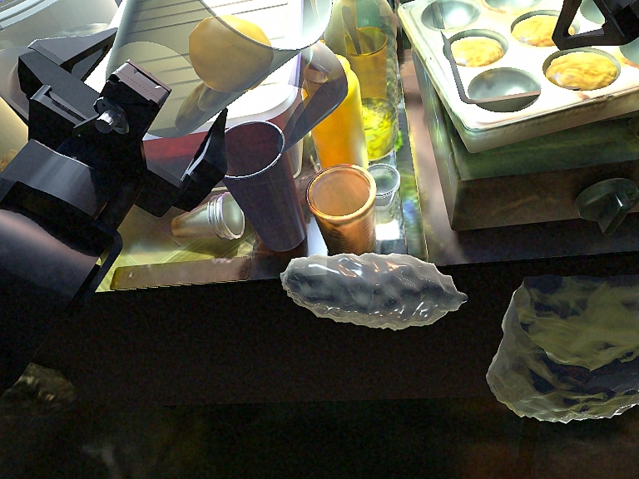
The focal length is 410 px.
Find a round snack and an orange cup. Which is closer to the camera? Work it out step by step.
Round snack: at (589, 66), depth ≈ 37.7 cm
Orange cup: at (349, 229), depth ≈ 41.9 cm
Compare the depths: 37.7 < 41.9
Answer: round snack
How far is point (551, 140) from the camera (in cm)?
40.3
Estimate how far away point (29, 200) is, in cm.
24.5
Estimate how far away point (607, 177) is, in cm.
39.0
